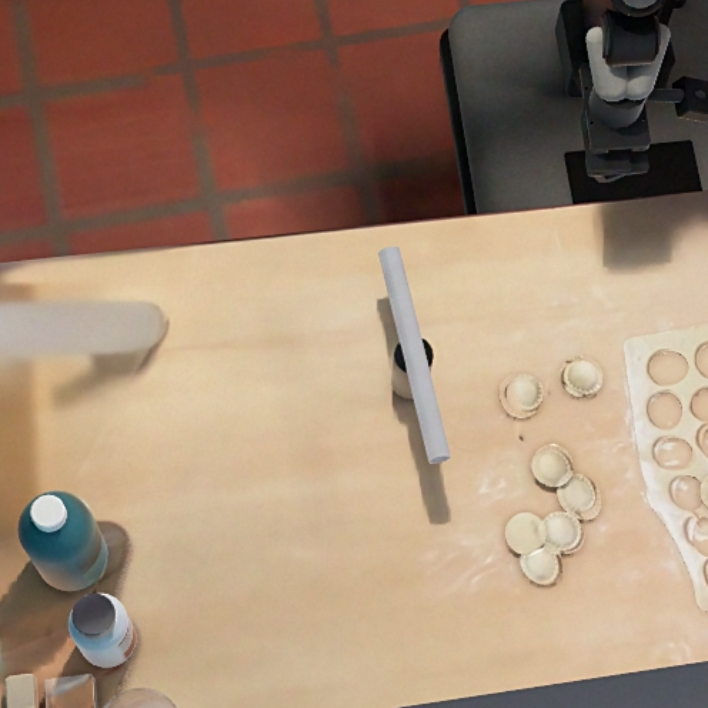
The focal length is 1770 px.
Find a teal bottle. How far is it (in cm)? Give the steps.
Position in the image: (76, 548)
Opposite edges: (31, 561), (95, 520)
Size in pixels = sqrt((95 - 31)**2 + (561 - 520)**2) = 76 px
True size ~ 7.6 cm
Distance = focal length * true size / size in pixels = 1770 * 7.6 / 76 = 177.0 cm
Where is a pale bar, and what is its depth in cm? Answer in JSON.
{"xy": [26, 705], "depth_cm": 181.8}
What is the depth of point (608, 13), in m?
1.798
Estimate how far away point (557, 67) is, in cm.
274.3
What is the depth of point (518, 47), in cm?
275.2
